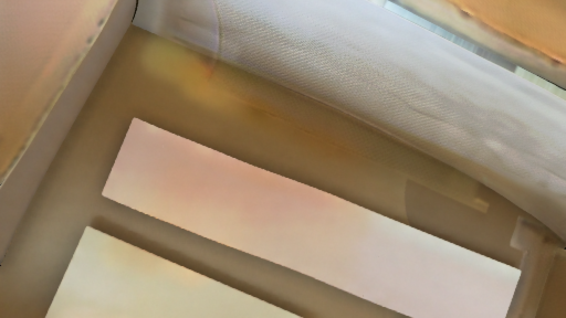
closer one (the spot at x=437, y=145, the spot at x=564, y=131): the spot at x=564, y=131
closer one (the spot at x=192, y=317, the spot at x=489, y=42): the spot at x=489, y=42
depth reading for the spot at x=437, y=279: 52.2 centimetres
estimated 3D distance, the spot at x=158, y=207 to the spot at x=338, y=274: 11.2 centimetres
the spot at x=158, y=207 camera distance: 50.3 centimetres
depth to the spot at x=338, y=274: 51.4 centimetres
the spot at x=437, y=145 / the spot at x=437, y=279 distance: 8.1 centimetres
